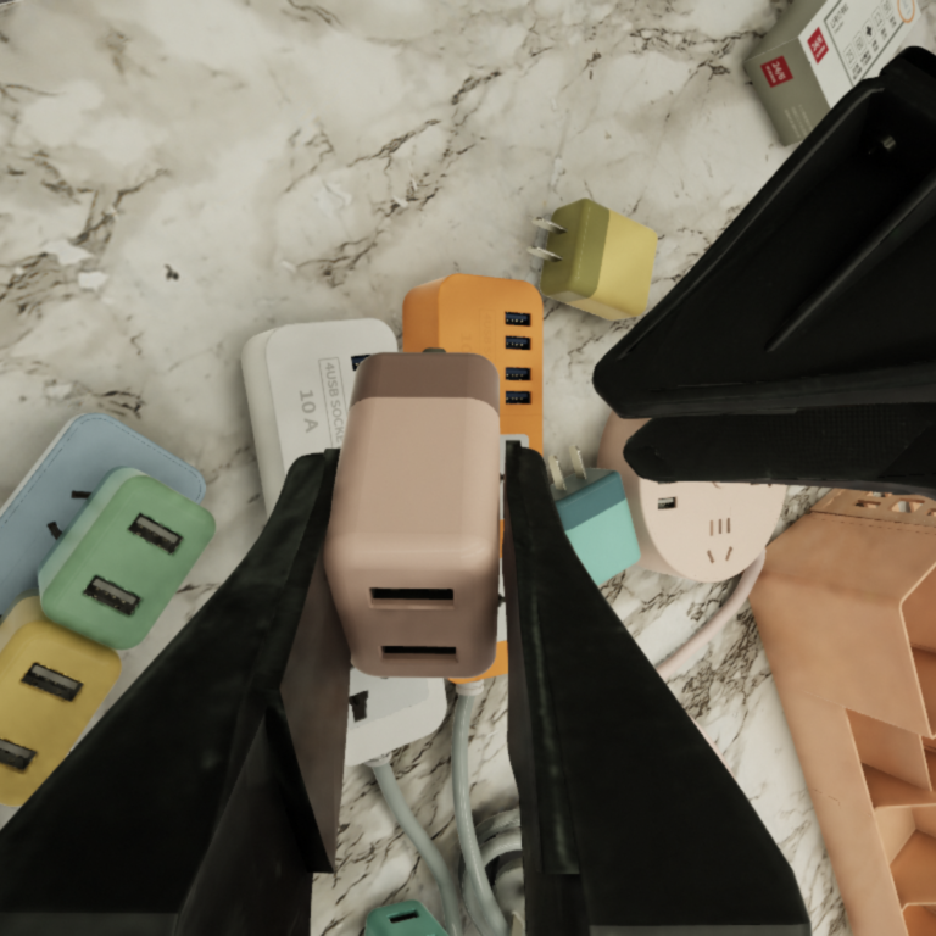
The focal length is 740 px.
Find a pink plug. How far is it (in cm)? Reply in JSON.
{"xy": [410, 438], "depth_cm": 11.9}
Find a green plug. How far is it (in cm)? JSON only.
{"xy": [137, 533], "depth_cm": 18.9}
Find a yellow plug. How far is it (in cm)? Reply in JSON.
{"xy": [29, 667], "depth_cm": 17.6}
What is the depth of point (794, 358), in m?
0.151
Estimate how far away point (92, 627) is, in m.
0.182
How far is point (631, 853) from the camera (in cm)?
7.1
